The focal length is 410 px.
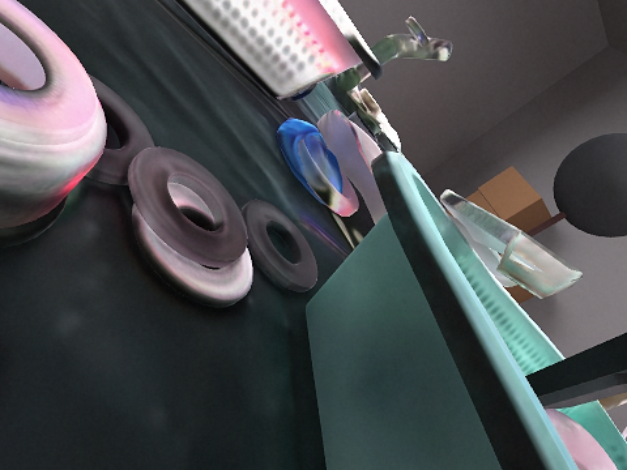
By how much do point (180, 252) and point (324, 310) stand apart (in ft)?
0.253

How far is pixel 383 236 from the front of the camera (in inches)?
7.12

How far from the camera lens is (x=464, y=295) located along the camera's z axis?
0.373ft

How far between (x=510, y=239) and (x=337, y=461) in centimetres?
10.4

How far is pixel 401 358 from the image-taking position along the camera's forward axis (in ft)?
0.468

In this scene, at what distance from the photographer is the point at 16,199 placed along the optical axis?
9.3 centimetres

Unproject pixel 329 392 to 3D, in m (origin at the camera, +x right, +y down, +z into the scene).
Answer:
(0.007, 0.064, 0.166)

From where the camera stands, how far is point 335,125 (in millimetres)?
356

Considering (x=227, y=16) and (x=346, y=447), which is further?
(x=227, y=16)

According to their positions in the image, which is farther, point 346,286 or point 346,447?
point 346,286

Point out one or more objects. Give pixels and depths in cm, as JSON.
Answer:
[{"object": "washer", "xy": [199, 285], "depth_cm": 14.8}]

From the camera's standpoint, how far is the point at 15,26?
103mm

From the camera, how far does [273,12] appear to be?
34.7cm

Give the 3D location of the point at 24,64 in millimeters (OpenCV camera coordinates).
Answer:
(-91, -53, 125)

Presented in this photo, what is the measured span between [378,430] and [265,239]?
0.352ft

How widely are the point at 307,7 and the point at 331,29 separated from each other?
2.8 cm

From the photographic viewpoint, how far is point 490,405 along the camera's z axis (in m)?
0.091

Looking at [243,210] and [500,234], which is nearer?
[500,234]
